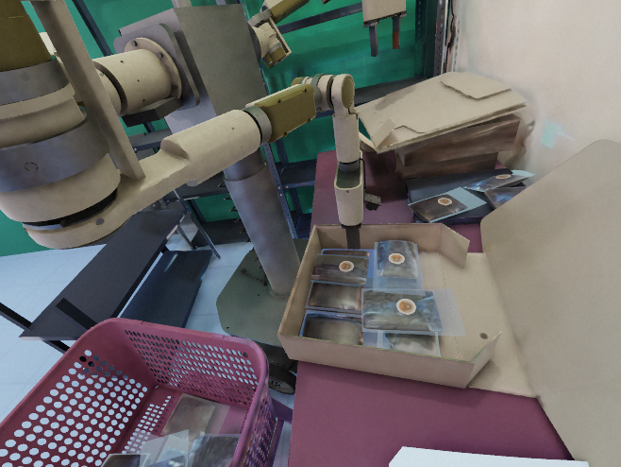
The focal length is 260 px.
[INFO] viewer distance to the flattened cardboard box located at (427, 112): 81 centimetres
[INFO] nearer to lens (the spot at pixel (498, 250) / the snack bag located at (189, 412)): the spot at pixel (498, 250)
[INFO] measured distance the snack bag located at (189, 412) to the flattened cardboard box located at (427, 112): 113 centimetres
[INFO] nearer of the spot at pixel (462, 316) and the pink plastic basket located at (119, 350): the spot at pixel (462, 316)
